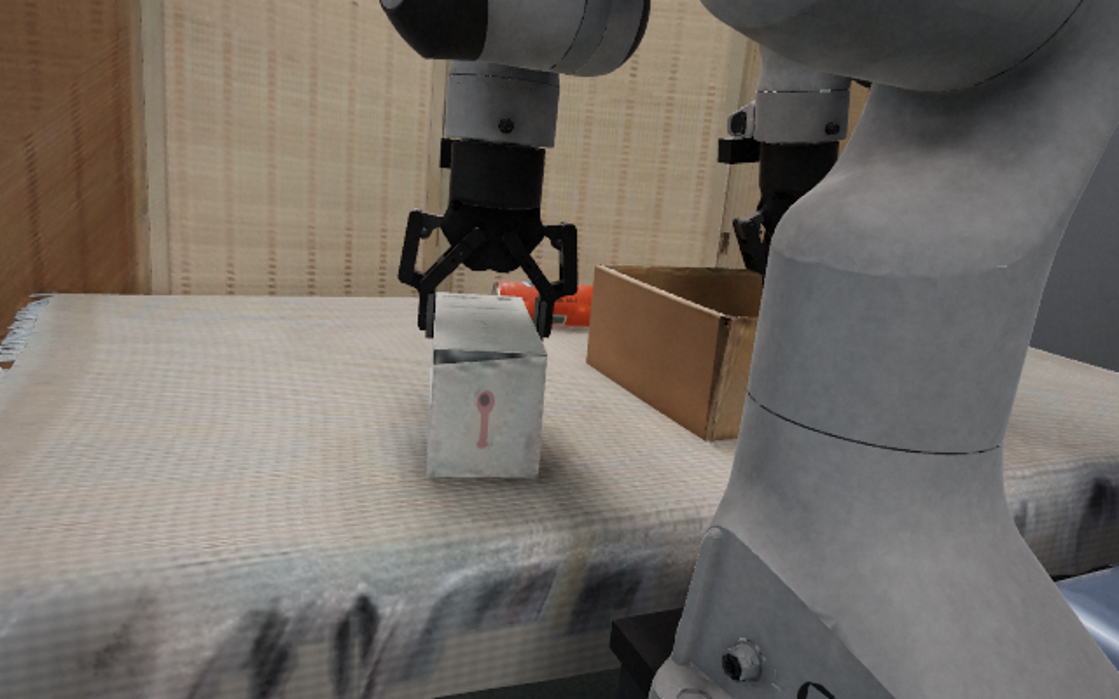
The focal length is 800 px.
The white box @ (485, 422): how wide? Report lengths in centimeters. ~8.5 cm.
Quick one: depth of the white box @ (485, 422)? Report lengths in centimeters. ~59.2 cm.
